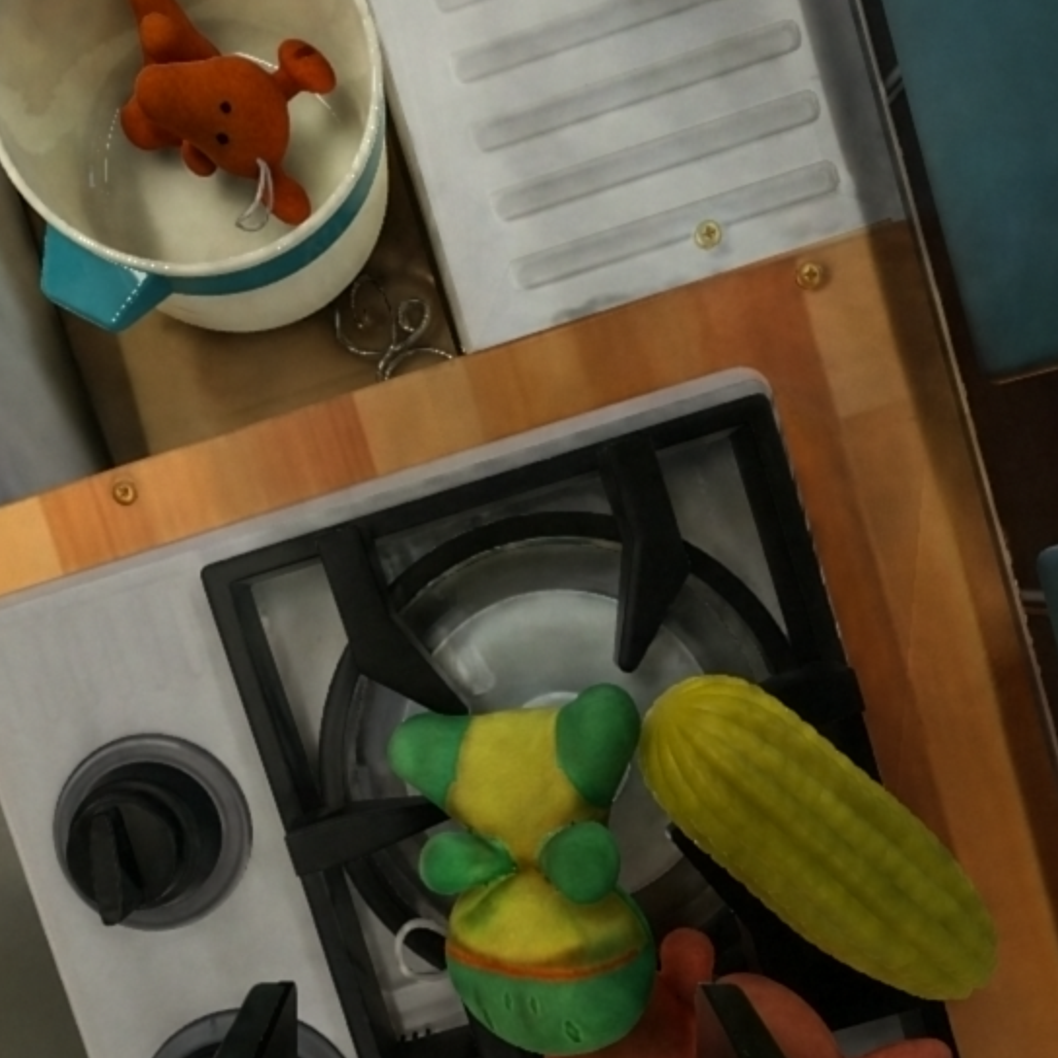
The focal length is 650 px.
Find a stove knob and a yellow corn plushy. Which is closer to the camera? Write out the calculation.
Stove knob: pixel (113, 833), depth ~ 14.6 cm
Yellow corn plushy: pixel (747, 776), depth ~ 11.0 cm
Comparison: 11.0 < 14.6
Closer to the camera: yellow corn plushy
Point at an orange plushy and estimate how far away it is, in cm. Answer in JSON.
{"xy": [232, 135], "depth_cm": 22.5}
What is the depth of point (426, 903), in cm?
16.5
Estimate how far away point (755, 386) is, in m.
0.157
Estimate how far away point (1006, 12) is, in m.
0.095
